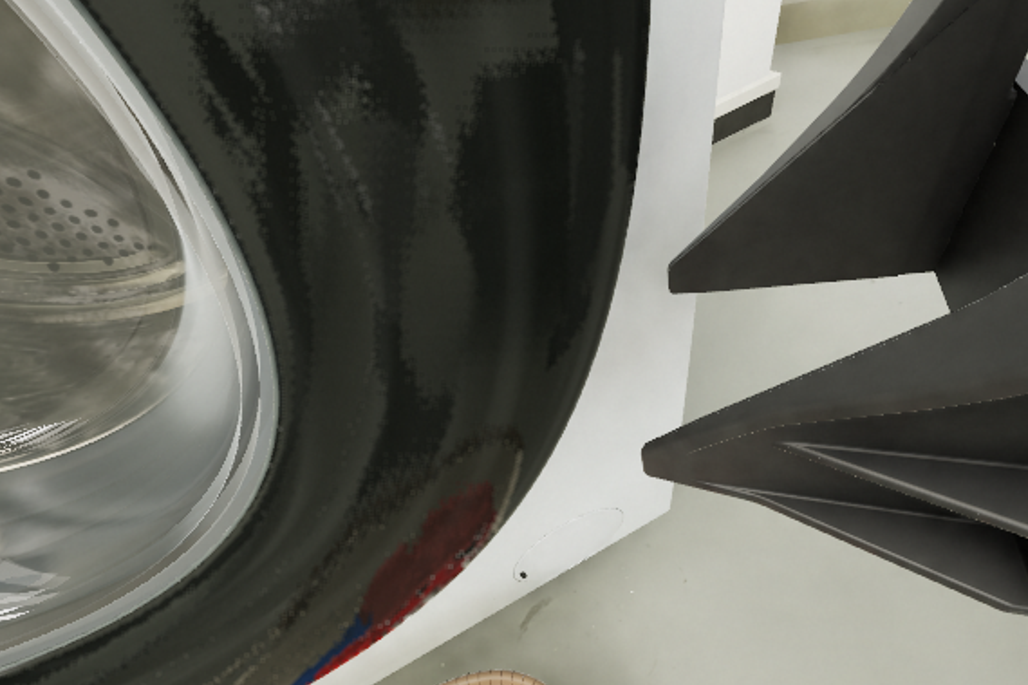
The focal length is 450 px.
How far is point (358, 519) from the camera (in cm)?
17.2
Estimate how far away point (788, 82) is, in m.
0.989
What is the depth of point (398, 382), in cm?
13.4
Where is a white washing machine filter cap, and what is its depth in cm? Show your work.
Location: (573, 548)
Edges: (514, 576), (621, 512)
Size in pixels = √((621 − 514)² + (576 − 512)²) = 125 px
True size ≈ 10.7 cm
Distance from the camera = focal length × true size / size in pixels = 450 × 10.7 / 125 = 38.5 cm
